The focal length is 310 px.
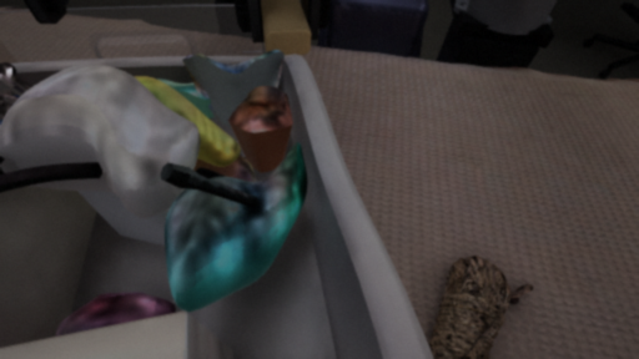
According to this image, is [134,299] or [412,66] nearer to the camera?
[134,299]

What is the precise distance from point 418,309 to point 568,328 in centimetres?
13.8

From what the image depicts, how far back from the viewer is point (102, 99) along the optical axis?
0.07 meters

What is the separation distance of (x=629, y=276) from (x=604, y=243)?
0.04 metres

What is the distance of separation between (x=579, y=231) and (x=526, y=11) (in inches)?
16.40

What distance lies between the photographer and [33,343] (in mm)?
40

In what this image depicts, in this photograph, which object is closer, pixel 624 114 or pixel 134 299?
pixel 134 299

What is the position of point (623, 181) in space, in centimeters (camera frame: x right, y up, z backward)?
(39.0, -0.2, -39.8)

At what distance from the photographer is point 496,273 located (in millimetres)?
274

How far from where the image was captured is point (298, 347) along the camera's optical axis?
95 millimetres

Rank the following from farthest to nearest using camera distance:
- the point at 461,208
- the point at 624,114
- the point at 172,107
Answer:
the point at 624,114
the point at 461,208
the point at 172,107

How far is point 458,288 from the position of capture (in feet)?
0.88

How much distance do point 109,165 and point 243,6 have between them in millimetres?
130

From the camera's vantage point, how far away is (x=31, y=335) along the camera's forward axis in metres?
0.08

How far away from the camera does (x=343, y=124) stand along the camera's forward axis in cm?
43.1

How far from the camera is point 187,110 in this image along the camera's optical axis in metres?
0.10

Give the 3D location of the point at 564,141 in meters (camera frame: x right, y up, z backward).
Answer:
(0.346, 0.054, -0.437)
